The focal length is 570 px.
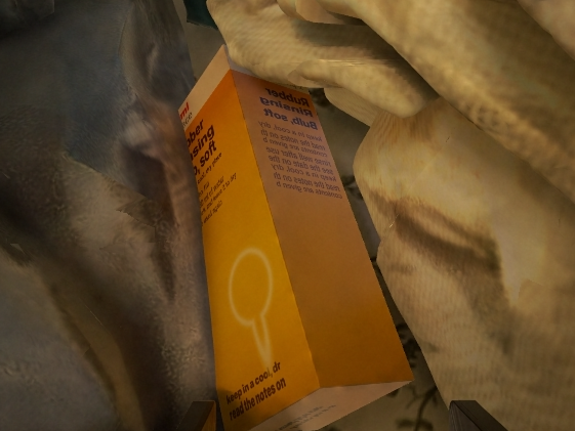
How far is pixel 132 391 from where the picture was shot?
6.68 inches

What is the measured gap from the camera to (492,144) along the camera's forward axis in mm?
159

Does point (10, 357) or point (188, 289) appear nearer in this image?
point (10, 357)

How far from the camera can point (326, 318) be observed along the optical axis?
0.159 metres

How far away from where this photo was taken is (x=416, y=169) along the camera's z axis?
19.4 cm

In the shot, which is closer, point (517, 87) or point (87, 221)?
point (517, 87)

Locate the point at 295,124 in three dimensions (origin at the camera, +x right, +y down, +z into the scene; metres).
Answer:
(0.003, -0.033, 0.205)

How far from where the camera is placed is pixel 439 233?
190 millimetres

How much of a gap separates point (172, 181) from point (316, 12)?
81 millimetres

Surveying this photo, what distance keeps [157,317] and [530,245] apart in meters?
0.116

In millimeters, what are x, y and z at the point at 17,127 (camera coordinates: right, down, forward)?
(-76, -25, 163)

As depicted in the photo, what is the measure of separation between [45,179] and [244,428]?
9.1cm

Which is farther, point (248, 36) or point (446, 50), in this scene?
point (248, 36)

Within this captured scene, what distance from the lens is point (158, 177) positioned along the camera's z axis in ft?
0.613

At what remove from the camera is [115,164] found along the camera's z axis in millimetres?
171

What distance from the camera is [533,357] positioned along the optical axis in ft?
0.552

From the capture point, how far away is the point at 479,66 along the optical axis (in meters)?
0.119

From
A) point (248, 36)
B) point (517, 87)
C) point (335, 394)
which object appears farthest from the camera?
point (248, 36)

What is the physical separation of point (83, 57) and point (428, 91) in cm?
11.5

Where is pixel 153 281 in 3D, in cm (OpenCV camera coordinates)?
(-4.4, 2.1, 18.7)

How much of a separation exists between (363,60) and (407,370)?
8.9 centimetres

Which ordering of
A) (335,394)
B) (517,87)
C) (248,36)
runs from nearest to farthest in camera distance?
1. (517,87)
2. (335,394)
3. (248,36)
